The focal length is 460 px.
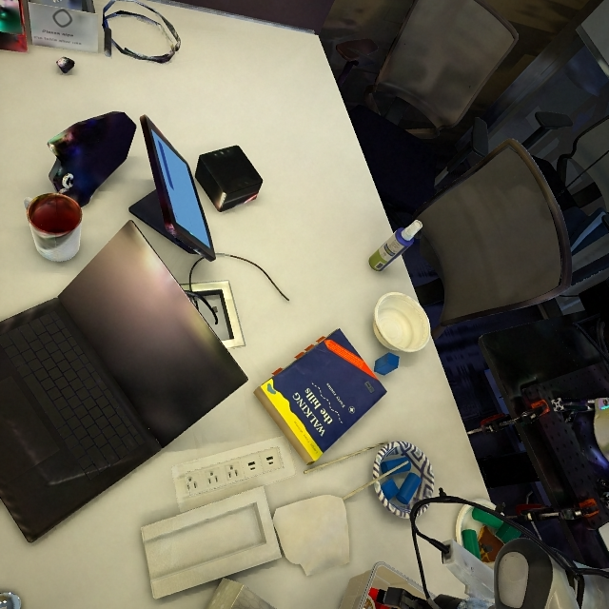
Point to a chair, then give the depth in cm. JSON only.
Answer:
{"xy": [462, 224], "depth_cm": 141.4}

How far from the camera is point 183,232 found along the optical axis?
0.845 m

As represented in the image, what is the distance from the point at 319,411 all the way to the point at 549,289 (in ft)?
2.191

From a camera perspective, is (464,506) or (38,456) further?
(464,506)

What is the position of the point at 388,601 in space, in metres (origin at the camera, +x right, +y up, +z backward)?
(0.141, -0.496, -0.764)

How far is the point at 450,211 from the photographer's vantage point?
4.696 feet

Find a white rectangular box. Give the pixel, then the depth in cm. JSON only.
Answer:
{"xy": [70, 27], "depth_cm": 107.7}

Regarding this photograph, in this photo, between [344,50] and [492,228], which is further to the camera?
[344,50]

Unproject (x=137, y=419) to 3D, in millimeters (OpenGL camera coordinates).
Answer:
(-298, -205, -818)

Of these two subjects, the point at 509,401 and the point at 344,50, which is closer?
the point at 509,401

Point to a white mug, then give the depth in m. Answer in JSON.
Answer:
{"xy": [54, 218], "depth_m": 0.889}

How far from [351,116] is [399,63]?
0.937 ft

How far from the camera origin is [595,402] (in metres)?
1.030

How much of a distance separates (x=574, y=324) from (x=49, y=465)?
3.910 ft

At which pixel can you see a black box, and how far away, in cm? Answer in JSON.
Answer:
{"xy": [219, 175], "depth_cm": 105.3}

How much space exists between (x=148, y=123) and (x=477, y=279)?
3.214ft

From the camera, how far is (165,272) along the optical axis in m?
0.776

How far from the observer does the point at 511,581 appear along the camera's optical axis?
2.077 ft

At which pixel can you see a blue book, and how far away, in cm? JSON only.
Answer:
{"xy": [319, 412], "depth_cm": 92.7}

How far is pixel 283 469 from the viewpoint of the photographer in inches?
35.23

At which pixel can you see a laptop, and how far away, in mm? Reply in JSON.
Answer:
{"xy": [130, 361], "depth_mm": 816}

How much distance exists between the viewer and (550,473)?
970 mm

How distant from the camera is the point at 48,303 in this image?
2.760 ft
